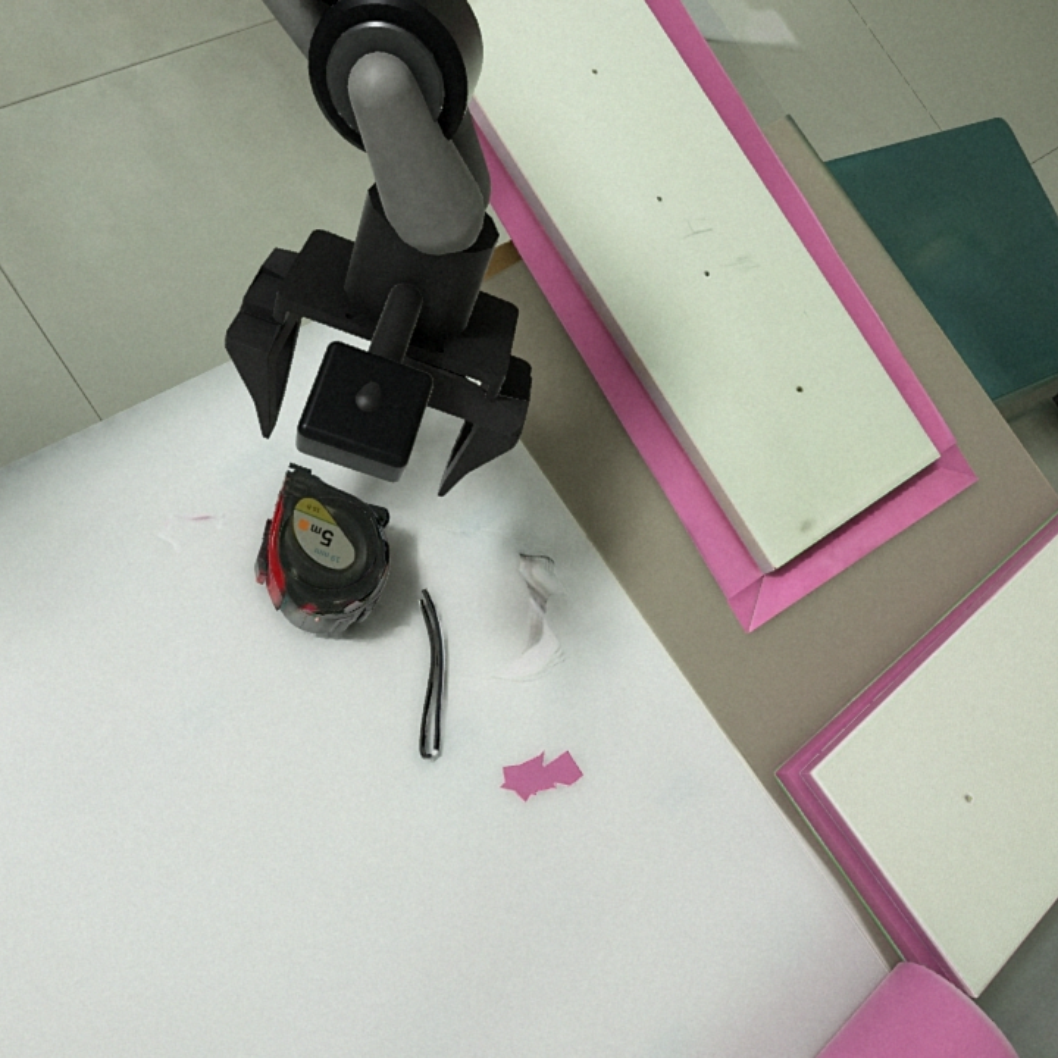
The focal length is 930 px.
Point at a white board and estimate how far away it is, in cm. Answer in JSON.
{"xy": [694, 337], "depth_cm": 64.5}
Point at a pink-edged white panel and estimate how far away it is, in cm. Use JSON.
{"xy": [800, 794], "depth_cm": 58.8}
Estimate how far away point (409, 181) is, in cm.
34.8
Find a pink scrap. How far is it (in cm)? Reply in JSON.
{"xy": [531, 776], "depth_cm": 55.1}
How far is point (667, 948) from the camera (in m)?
0.554
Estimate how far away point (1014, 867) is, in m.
0.601
